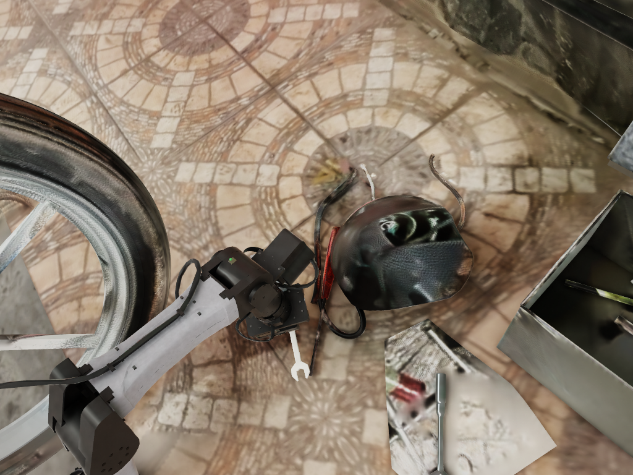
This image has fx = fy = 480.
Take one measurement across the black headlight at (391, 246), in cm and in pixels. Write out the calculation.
True span ≈ 25.7 cm
Opposite edges: (330, 255), (461, 236)
Apparent span = √((461 - 330)² + (255 - 236)²) = 132 px
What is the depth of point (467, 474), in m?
0.799
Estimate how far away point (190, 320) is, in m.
0.575
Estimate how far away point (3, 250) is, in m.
0.672
